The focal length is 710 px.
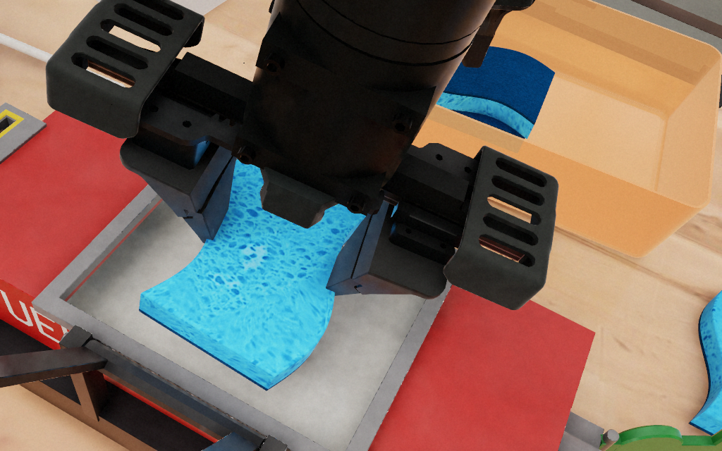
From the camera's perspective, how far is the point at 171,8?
0.832 feet

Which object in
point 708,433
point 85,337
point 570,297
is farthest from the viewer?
point 570,297

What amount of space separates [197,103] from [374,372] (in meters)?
0.170

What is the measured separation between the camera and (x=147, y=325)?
350 millimetres

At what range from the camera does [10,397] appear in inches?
14.09

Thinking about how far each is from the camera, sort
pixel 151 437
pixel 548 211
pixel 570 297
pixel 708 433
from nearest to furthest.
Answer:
pixel 548 211, pixel 151 437, pixel 708 433, pixel 570 297

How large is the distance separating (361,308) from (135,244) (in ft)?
0.411

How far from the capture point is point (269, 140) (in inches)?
8.77

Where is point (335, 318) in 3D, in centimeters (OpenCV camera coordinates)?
(-1.3, 4.8, 37.0)

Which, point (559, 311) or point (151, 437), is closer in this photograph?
point (151, 437)

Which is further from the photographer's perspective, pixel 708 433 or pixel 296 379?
pixel 708 433

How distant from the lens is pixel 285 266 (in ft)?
1.002

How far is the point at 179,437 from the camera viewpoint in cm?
33.4

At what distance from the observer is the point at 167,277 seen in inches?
14.50

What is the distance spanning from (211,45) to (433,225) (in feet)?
1.147

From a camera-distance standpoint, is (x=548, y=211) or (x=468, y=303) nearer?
(x=548, y=211)

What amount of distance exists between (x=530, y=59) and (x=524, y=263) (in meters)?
0.318

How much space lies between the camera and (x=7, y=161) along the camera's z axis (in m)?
0.353

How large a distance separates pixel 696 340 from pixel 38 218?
392 millimetres

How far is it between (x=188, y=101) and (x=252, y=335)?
0.314ft

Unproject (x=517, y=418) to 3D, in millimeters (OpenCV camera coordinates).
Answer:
(69, 86, 314)

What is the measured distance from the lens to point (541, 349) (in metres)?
0.338

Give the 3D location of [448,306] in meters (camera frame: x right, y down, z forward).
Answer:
(0.042, 0.039, 0.344)
